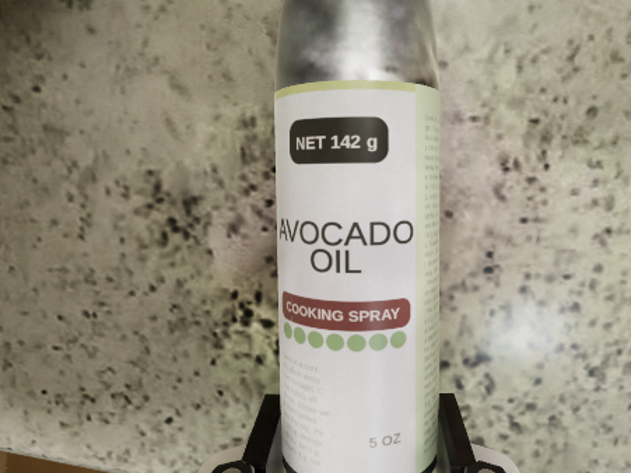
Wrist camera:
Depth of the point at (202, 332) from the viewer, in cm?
19 cm
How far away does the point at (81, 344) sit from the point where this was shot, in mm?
201 mm
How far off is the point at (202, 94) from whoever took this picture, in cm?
17 cm
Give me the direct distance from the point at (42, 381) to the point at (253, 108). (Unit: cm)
15 cm
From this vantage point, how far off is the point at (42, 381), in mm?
206 mm
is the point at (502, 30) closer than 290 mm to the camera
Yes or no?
yes
